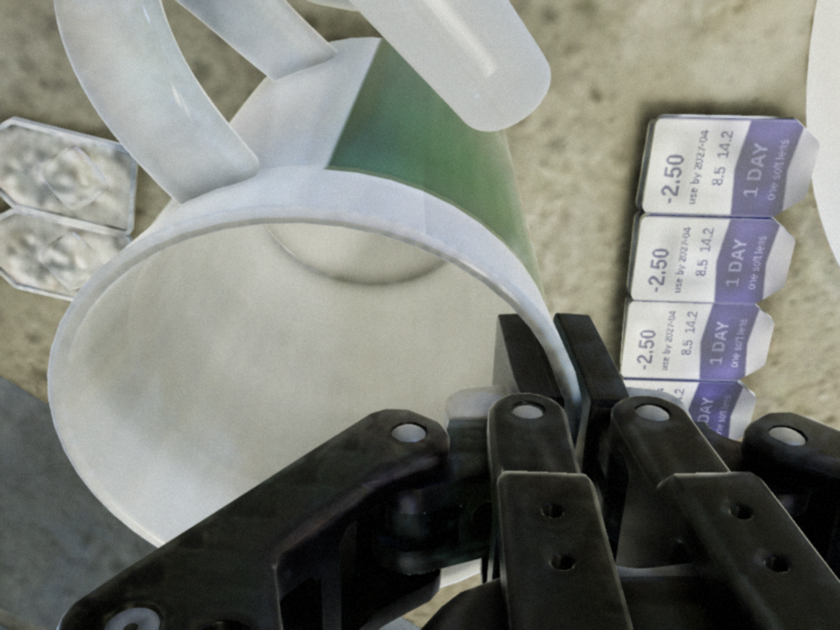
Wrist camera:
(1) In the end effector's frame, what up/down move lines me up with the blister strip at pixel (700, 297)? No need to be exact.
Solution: down 0.02 m
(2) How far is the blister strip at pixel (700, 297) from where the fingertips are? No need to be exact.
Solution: 0.11 m
